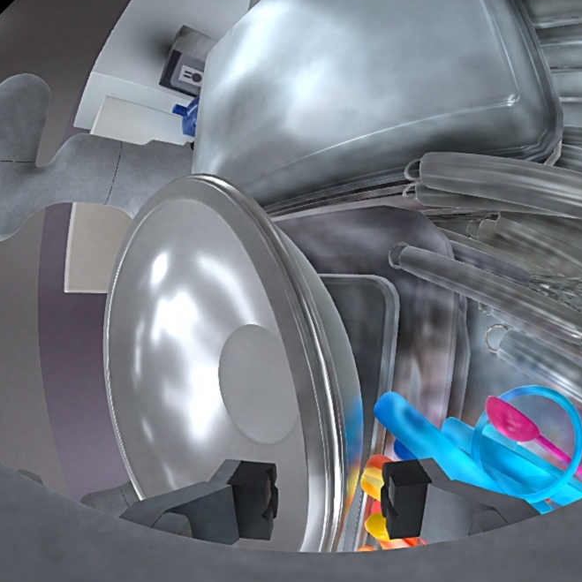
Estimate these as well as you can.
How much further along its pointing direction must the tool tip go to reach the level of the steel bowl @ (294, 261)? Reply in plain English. Still 0.4 inches.
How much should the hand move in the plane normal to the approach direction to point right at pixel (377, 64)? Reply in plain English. It's 1.0 inches to the right and 6.8 inches up.
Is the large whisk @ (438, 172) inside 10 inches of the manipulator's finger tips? Yes.
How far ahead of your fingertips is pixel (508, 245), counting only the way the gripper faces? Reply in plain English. That'd be 2.8 inches.
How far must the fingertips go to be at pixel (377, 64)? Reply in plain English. Roughly 7.0 inches.
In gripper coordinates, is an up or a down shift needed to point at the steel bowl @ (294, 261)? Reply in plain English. The gripper should go up.
